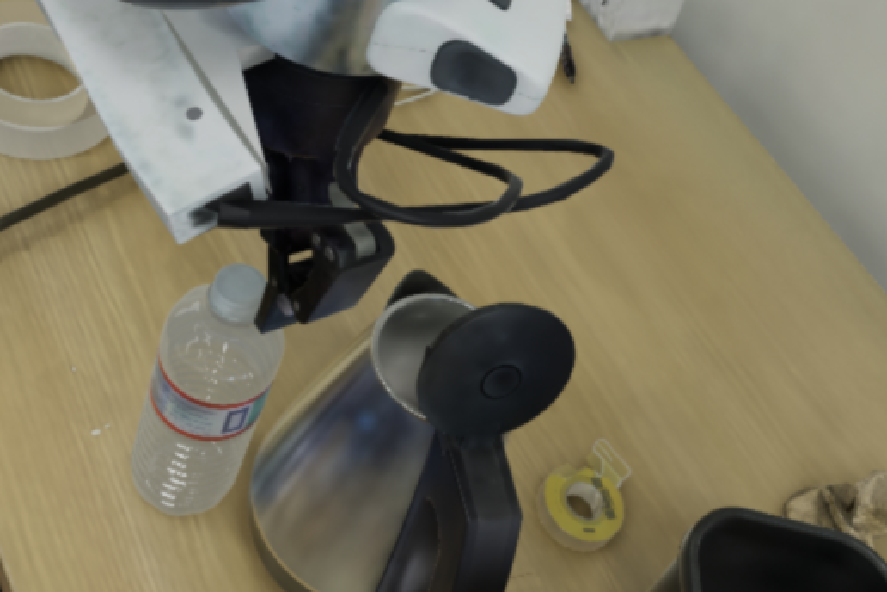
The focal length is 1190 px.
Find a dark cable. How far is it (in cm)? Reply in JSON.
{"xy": [93, 183], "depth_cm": 80.5}
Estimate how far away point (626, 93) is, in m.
1.09
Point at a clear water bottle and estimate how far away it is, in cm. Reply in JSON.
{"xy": [203, 450], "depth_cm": 63.8}
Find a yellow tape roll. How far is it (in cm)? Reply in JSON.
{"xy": [611, 475], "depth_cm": 79.3}
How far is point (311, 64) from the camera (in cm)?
41.6
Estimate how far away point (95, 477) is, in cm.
69.7
